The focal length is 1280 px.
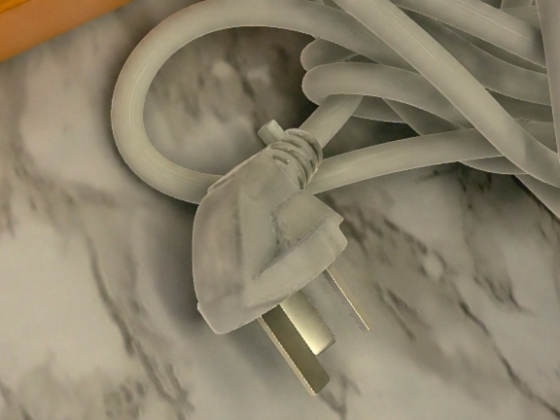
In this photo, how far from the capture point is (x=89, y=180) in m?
0.28

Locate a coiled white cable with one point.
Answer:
(519, 132)

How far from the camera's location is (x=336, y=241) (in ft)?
0.83

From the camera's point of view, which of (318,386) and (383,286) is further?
(383,286)

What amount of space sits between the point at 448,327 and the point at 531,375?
0.02 metres

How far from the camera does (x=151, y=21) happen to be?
11.53 inches

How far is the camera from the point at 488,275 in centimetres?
30.2

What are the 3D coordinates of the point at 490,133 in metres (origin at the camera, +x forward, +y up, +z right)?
(0.265, 0.016, 0.044)

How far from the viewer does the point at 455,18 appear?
10.26 inches

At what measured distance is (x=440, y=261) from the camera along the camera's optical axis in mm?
299

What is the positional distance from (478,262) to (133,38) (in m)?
0.10

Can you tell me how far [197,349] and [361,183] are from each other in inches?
2.28

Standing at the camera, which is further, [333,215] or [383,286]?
[383,286]

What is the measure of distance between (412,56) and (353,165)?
38 millimetres

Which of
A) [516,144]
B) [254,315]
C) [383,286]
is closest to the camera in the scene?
[254,315]

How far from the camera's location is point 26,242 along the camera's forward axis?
266 millimetres

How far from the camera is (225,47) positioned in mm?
297

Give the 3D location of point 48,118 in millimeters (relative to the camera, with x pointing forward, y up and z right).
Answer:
(277, 20, -50)
